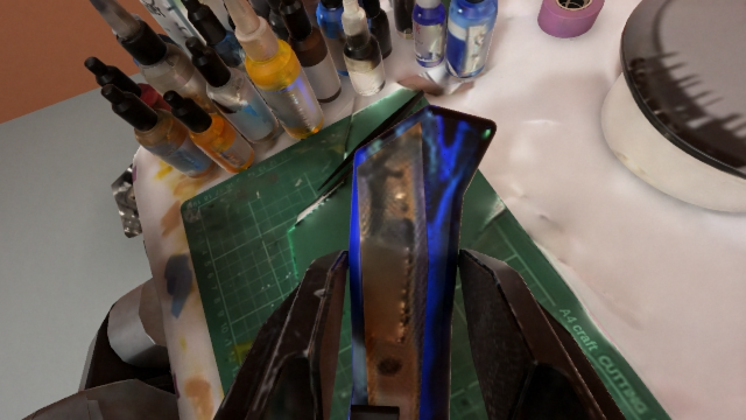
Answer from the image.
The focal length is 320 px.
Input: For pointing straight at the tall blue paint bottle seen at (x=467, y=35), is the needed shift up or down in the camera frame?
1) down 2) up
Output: 2)
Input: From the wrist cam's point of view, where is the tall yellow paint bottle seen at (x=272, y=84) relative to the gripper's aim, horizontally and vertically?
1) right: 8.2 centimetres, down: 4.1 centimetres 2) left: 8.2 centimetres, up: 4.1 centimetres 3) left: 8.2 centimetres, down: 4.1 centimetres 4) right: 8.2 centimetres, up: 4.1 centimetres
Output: 2)
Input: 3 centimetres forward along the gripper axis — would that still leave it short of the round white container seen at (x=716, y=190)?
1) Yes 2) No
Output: 1)
